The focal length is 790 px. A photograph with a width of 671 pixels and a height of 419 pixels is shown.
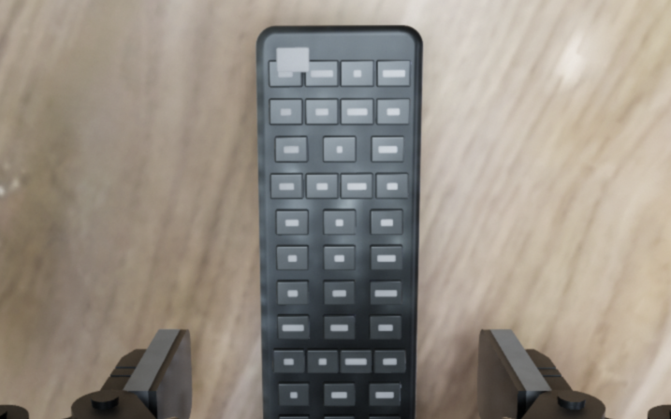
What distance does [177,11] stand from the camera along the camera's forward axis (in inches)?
8.15

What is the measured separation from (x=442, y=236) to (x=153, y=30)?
9.6cm

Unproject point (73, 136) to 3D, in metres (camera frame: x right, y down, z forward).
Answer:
(-0.071, -0.020, 0.214)

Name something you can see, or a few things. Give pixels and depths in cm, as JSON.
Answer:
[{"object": "black tv remote", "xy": [314, 149], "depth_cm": 19.6}]

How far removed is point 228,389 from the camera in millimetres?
229

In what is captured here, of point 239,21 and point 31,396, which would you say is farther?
point 31,396

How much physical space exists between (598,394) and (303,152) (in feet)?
0.371

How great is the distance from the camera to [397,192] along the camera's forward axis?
7.78 inches

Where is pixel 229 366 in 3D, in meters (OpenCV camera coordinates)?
(-0.030, 0.045, 0.228)

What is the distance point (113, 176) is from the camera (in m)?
0.216

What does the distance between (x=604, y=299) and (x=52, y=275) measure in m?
0.155

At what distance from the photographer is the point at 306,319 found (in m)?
0.204

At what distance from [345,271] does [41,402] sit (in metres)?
0.100

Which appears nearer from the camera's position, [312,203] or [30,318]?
[312,203]

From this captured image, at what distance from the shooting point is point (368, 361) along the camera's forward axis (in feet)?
0.679

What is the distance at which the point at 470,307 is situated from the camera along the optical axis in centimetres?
22.5

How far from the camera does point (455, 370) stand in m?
0.229
